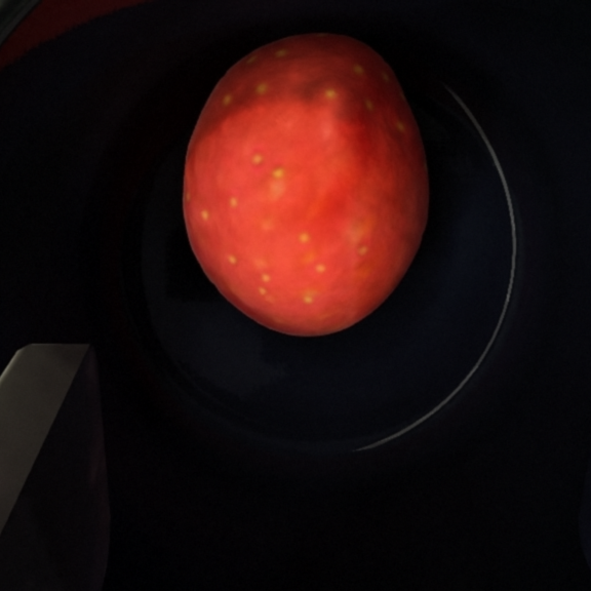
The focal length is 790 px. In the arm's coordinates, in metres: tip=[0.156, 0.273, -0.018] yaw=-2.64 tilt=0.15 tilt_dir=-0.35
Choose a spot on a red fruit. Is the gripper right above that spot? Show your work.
Red fruit: at (330, 182)
Going straight down, the gripper lands at: (344, 276)
Error right in the image: about -0.003 m
Error up in the image: about 0.017 m
Image right, in the arm's axes = (cos(yaw), sin(yaw)) = (cos(-2.64), sin(-2.64)) = (-0.877, -0.481)
Image up, in the arm's axes = (-sin(yaw), cos(yaw)) = (0.481, -0.877)
Move = error right * image right + error up * image up = -0.003 * (-0.877, -0.481) + 0.017 * (0.481, -0.877) = (0.011, -0.013) m
Goal = tip + move = (0.156, 0.273) + (0.011, -0.013) = (0.167, 0.260) m
Length of the move = sqrt(0.011^2 + (-0.013)^2) = 0.017 m
Lined up (within 0.02 m)? 0.017 < 0.02, so yes
